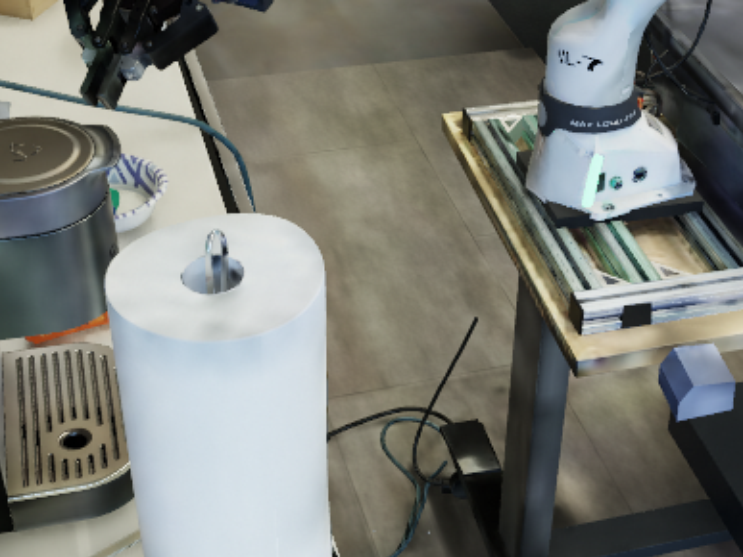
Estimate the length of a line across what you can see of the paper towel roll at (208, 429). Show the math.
True size ≈ 13.9 cm
Edges: (126, 441), (325, 413)
Size in pixels = √((325 - 126)² + (441 - 413)²) = 201 px
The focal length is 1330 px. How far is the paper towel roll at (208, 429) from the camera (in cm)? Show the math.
Distance from the camera = focal length · true size / size in pixels = 1330 · 13.9 / 201 = 92.0 cm
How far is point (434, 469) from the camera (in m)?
2.465
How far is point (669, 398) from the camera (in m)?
1.545
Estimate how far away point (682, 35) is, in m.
1.798
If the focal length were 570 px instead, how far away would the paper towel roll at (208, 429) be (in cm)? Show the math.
Distance from the camera = focal length · true size / size in pixels = 570 · 13.9 / 201 = 39.4 cm
